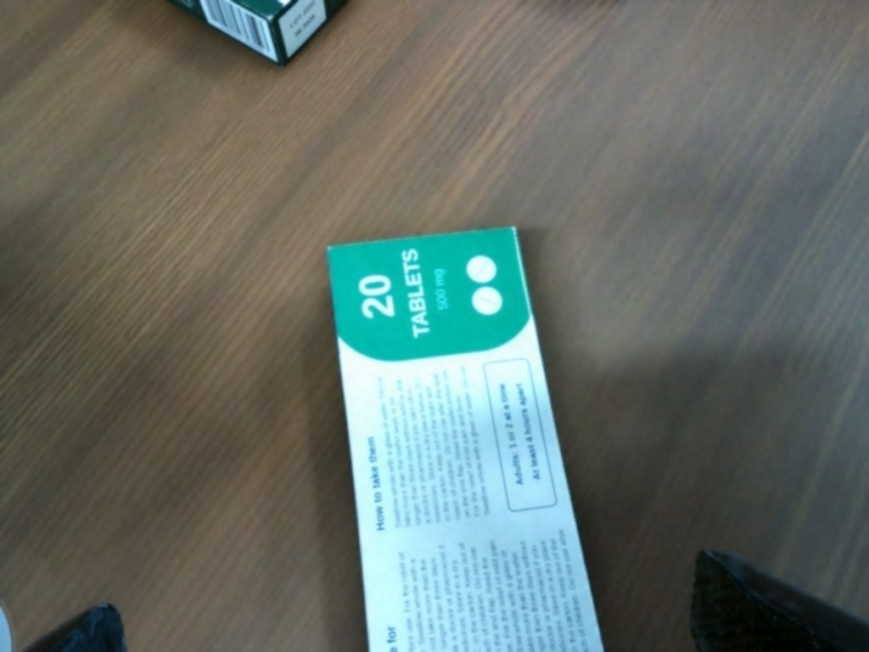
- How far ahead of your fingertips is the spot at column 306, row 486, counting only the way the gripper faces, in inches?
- Approx. 3.4 in.
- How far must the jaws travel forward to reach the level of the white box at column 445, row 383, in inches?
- 3.1 in in the pointing direction.
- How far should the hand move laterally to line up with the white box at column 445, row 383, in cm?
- My estimate is 1.1 cm right.
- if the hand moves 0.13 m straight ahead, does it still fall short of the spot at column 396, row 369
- nope
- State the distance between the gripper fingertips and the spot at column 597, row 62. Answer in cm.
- Approximately 20.1 cm.
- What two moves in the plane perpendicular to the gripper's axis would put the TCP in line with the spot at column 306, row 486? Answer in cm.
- It's 2.5 cm left and 3.3 cm down.
